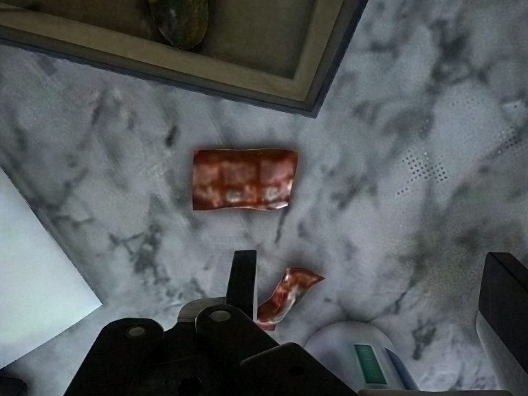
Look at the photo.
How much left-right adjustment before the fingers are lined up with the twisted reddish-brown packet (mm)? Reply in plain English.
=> Compared with the fingertips, the twisted reddish-brown packet sits off to the side by 24 mm to the left.
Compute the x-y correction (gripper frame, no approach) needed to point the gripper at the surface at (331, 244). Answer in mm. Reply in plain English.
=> Aligning the claw with the surface at (331, 244) in the gripper frame takes 8 mm to the right and 52 mm down.
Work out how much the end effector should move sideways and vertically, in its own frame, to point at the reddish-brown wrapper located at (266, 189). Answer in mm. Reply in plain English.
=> In the gripper's frame, pointing the fingers straight at the reddish-brown wrapper located at (266, 189) calls for a shift of 34 mm to the left and 12 mm down.
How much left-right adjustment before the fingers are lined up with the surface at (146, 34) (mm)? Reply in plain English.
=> Compared with the fingertips, the surface at (146, 34) sits off to the side by 100 mm to the left.
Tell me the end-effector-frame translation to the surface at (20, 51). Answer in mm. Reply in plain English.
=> In the tool frame, the offset from the fingertips to the surface at (20, 51) is 173 mm to the left, 66 mm up and 141 mm forward.
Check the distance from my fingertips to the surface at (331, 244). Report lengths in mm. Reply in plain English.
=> The distance separating the surface at (331, 244) from the fingertips is 151 mm.
